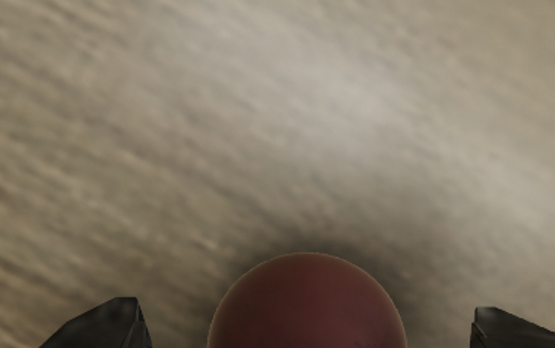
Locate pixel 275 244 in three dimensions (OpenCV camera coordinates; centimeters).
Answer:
(0.0, 1.2, 13.0)

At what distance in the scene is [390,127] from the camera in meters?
0.126

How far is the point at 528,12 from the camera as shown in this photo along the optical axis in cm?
12.2

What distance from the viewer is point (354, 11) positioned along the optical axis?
12.2 cm

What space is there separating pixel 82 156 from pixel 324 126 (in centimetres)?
3.9

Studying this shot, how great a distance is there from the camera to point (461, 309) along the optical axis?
13.4cm

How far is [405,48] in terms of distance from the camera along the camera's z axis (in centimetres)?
12.3

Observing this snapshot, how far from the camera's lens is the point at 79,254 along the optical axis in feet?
0.428

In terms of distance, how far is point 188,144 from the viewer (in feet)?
0.414

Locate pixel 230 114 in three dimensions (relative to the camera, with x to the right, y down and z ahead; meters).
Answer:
(-0.008, -0.009, 0.125)

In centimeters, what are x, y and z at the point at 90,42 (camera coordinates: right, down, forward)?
(-2.9, -2.0, 12.2)

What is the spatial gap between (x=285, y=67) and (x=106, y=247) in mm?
42

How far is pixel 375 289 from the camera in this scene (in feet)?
0.395

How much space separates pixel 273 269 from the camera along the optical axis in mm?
120
